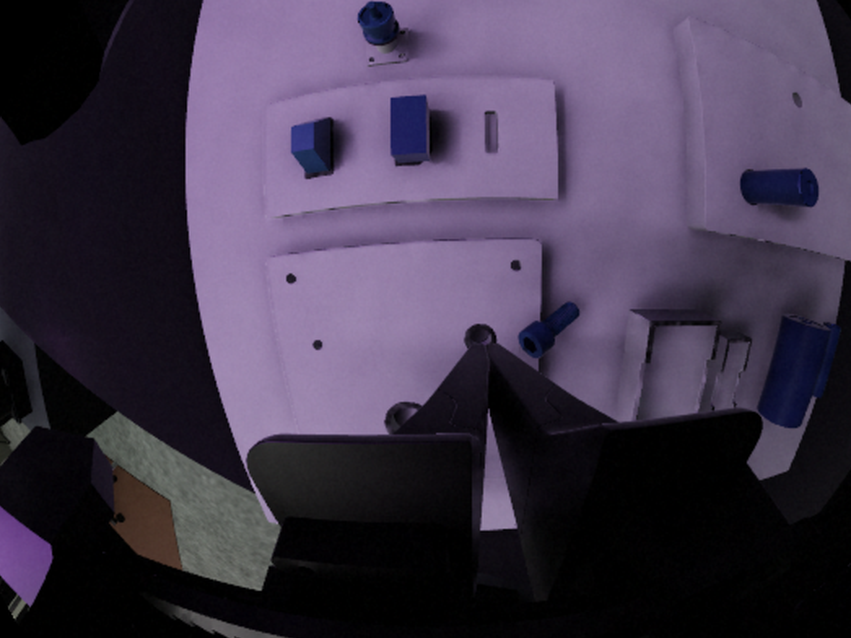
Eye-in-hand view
Find the left/right offset of the large blue cylinder at x=778, y=396 relative to the tips of the gripper. Answer in inches. right: 6.6
Please find the distance between the small blue fastener at x=534, y=339 and the gripper's fingertips. Answer in inches. Digits only. 1.1
to point at the blue angular peg at x=318, y=131 how must the gripper move in left right and up down
Answer in inches. left: 2.2, up: 2.9
Work out how far the gripper fingertips are from the surface at x=607, y=165. Answer in inches. Digits only. 3.8
Find the gripper displacement, left-right and up-down in the camera view, that aligns it with the blue cylinder at x=755, y=191. Answer in inches. right: 4.7, up: 2.5
